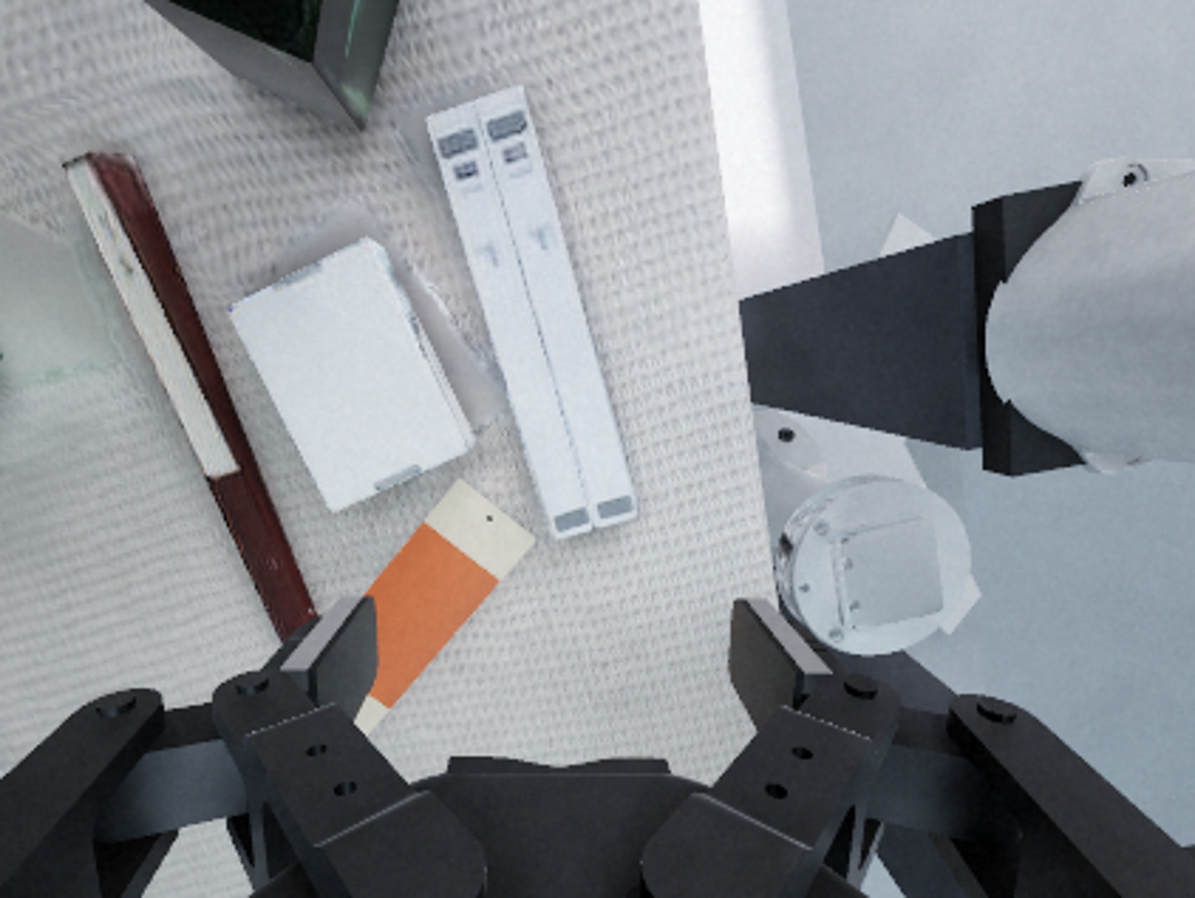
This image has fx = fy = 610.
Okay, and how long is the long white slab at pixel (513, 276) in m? 0.264 m or so.
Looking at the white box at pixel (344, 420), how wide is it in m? The white box at pixel (344, 420): about 0.097 m.
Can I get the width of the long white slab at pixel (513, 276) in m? The long white slab at pixel (513, 276): about 0.059 m.
